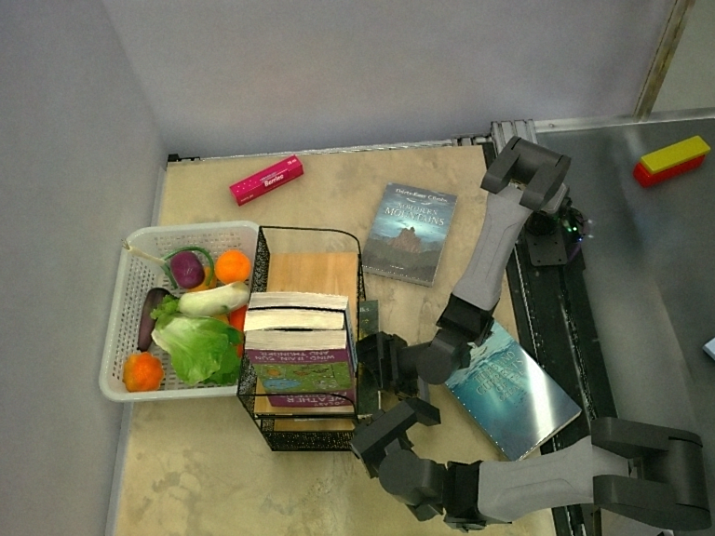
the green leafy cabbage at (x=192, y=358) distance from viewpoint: 1145 mm
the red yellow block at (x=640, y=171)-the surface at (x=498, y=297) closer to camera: the surface at (x=498, y=297)
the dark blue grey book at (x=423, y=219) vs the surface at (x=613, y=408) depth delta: 219 mm
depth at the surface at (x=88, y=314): 1128 mm
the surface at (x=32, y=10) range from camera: 998 mm
